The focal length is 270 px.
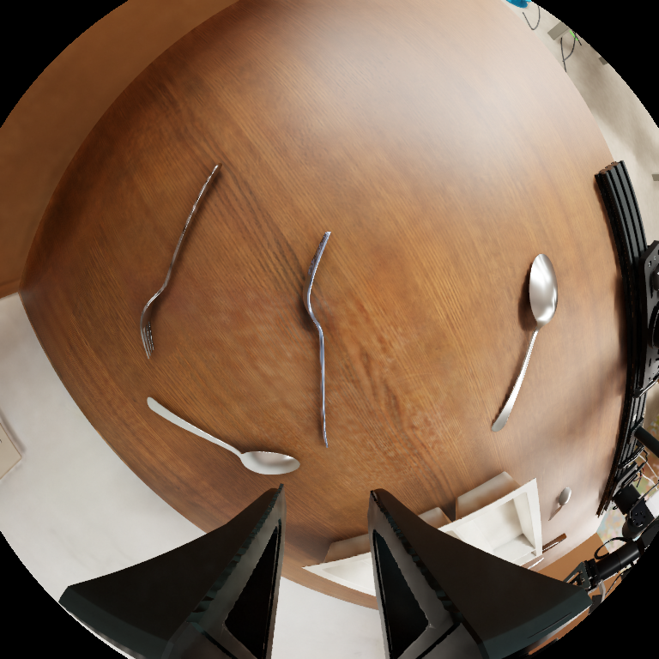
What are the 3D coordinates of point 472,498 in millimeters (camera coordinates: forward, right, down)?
(255, 181, 215)

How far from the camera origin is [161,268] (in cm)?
20.4

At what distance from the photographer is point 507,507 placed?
11.44 inches

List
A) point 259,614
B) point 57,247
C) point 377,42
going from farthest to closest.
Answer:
point 57,247
point 377,42
point 259,614

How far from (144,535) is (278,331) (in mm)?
396

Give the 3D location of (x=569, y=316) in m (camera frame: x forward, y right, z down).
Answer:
(0.197, 0.250, -0.014)

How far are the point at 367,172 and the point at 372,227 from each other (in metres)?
0.044

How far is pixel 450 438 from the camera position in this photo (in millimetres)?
245

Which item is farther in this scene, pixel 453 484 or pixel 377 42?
pixel 453 484

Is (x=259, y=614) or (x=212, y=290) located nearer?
(x=259, y=614)

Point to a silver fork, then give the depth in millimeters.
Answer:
[307,281], 183 millimeters

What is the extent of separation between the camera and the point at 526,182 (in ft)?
0.536

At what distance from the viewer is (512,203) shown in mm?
171

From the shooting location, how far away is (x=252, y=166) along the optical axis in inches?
6.90

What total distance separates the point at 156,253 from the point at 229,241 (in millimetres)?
77

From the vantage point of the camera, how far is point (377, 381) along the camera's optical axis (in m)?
0.227

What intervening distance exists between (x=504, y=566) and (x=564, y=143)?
325 millimetres

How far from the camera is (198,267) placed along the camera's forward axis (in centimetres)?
20.2

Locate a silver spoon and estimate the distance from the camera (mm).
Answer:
[543, 305], 177 mm
